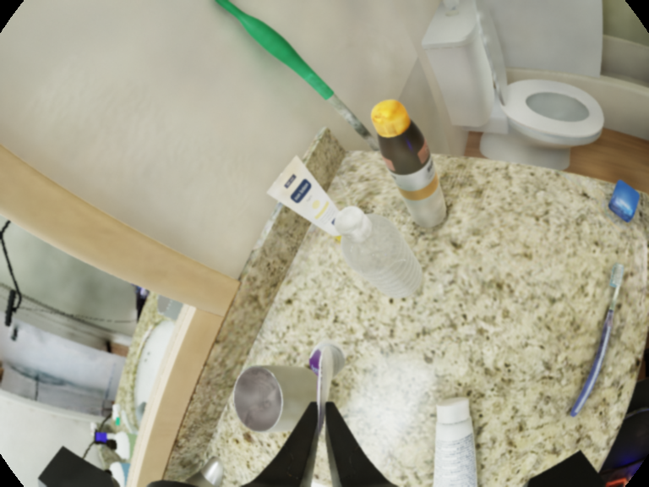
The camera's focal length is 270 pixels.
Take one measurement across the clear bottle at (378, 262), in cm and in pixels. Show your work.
Actual size: about 5.7 cm
Opposite edges: (363, 278), (403, 238)
Size in the image = sqrt((403 - 363)^2 + (278 - 238)^2) = 57 px
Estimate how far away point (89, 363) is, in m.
0.230
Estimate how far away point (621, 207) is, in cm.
18.3
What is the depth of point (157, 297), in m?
0.305
